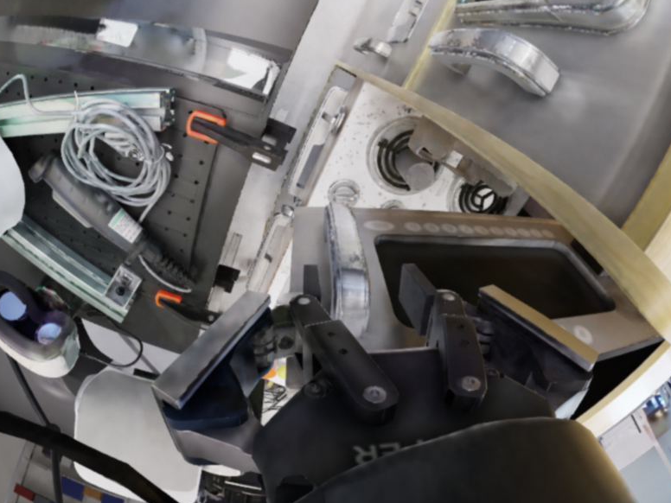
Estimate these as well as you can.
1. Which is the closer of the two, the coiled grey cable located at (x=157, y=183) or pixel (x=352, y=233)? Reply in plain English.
In the comparison between the coiled grey cable located at (x=157, y=183) and pixel (x=352, y=233), the closer to the camera is pixel (x=352, y=233).
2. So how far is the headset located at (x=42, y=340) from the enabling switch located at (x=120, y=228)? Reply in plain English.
In the real scene, the headset located at (x=42, y=340) and the enabling switch located at (x=120, y=228) are separated by 8.9 in, point to point.
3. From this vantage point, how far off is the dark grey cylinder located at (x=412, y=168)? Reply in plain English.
From the viewpoint of this photo, the dark grey cylinder located at (x=412, y=168) is 16.8 in away.
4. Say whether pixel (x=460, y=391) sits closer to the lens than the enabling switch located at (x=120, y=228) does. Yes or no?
yes
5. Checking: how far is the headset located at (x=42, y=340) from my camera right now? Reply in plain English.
Seen from the camera, the headset located at (x=42, y=340) lies at a depth of 12.4 in.
